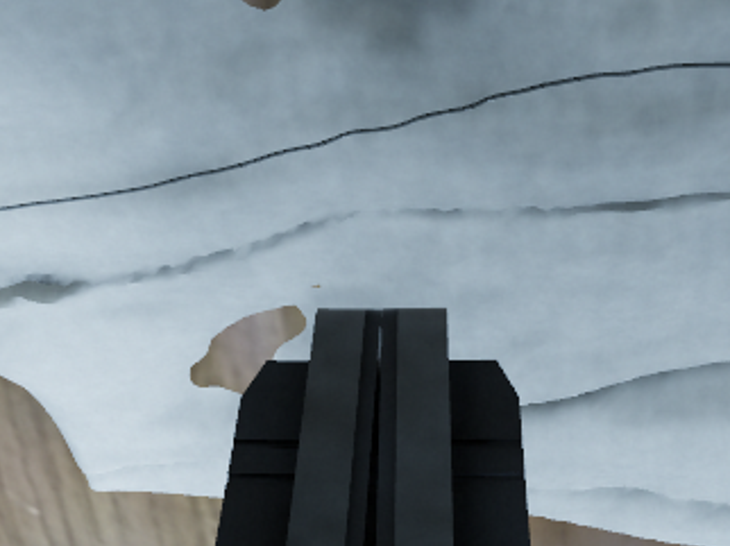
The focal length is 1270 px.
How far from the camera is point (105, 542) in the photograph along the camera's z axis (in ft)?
0.77

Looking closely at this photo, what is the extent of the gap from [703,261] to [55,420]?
0.351 feet

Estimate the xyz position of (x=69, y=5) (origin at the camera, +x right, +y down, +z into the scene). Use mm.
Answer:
(-34, -31, 151)

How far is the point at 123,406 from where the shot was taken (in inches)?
8.00

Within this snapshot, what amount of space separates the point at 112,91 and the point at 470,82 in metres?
0.04

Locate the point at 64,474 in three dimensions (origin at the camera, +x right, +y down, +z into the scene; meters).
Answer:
(-0.052, 0.035, 0.222)

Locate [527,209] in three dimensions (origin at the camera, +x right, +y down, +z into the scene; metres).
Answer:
(0.021, -0.008, 0.166)

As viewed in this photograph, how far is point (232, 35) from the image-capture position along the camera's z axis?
6.21 inches

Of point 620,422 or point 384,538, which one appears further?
point 620,422

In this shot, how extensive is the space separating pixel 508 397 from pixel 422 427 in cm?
1.2

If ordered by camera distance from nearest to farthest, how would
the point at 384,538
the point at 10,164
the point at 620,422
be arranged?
the point at 384,538, the point at 10,164, the point at 620,422

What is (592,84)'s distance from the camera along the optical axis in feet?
0.50

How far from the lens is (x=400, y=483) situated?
11.3 cm

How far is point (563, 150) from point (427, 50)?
0.02m

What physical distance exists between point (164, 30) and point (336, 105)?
0.02m

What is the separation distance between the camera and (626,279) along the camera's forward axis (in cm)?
17.5

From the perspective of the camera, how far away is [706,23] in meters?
0.15

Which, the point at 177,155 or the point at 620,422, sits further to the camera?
the point at 620,422

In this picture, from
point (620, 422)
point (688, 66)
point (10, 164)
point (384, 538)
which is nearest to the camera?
point (384, 538)

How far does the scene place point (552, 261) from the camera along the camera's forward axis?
0.17 m

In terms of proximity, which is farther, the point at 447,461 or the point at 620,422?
the point at 620,422

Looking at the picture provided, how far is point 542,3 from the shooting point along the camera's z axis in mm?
147

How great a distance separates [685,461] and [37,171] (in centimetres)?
10.9
